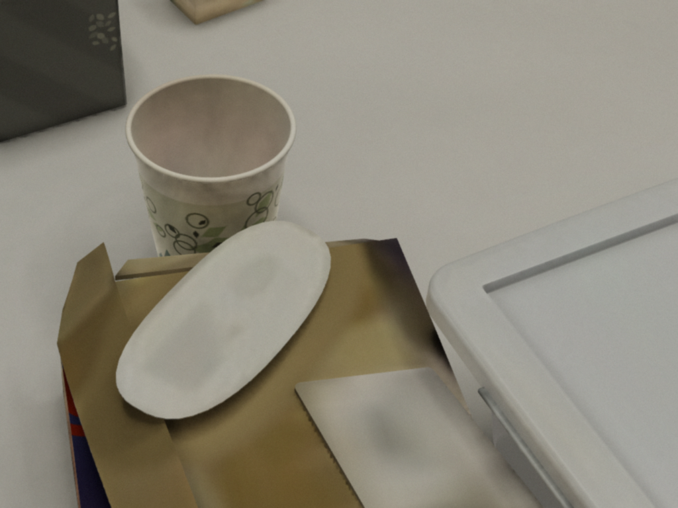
1. Estimate the distance from the camera to the point at (418, 23).
95.2cm
2. How far away does the point at (179, 423) sit from the point where this was shot?
57.6cm
3. Who's closer to the camera, the paper cup @ (242, 145) or the point at (586, 477)?
The point at (586, 477)
4. Find the difference in distance from the camera, the point at (512, 107) versus the point at (373, 296).
24.6cm
5. Give me the direct distance from the paper cup @ (242, 145) to the point at (512, 107).
23.0cm
